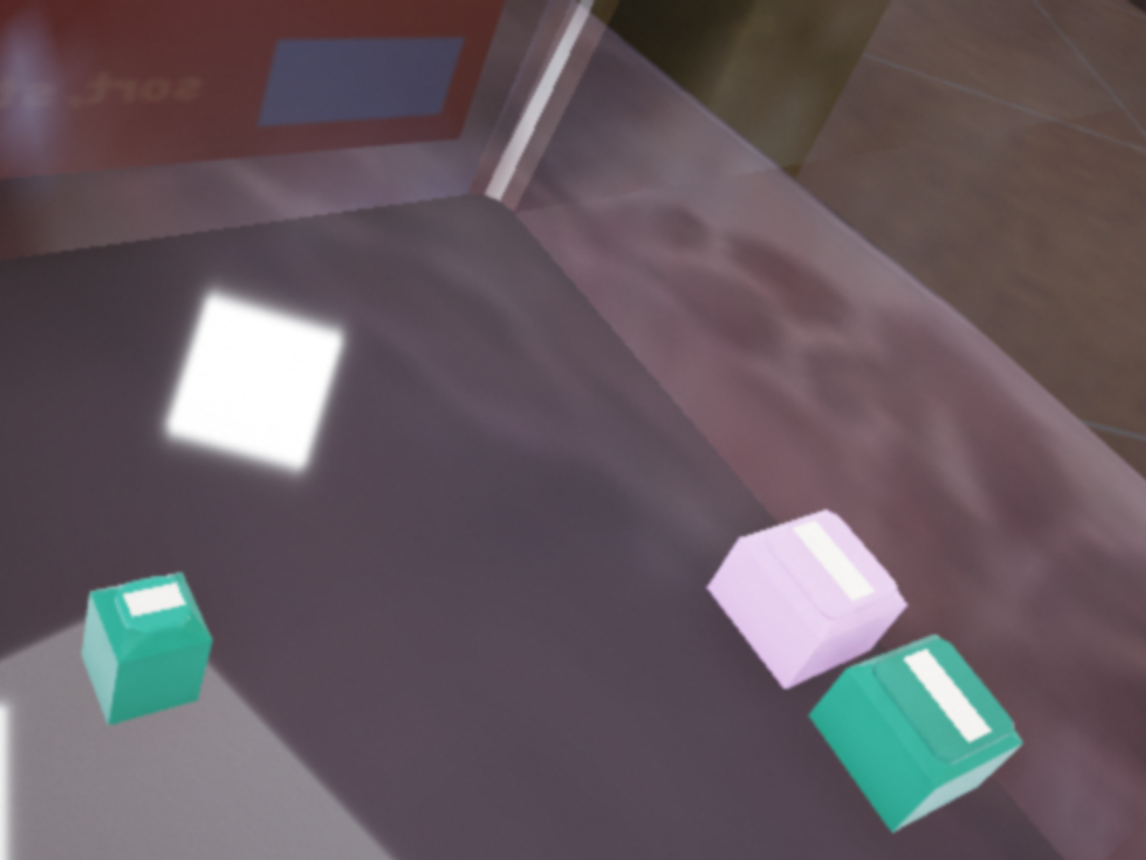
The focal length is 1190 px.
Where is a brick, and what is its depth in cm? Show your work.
Pixel: (917, 696)
Endpoints: (868, 659), (963, 793)
Size in pixels = sqrt((963 - 868)^2 + (793 - 659)^2) = 164 px
Physical size ≈ 1.9 cm
Depth = focal length * physical size / size in pixels = 1190 * 1.9 / 164 = 13.8 cm
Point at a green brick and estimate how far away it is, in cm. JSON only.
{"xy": [157, 654], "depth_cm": 10.1}
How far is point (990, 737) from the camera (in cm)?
13.1
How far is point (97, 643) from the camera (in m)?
0.104
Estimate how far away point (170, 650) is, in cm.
10.2
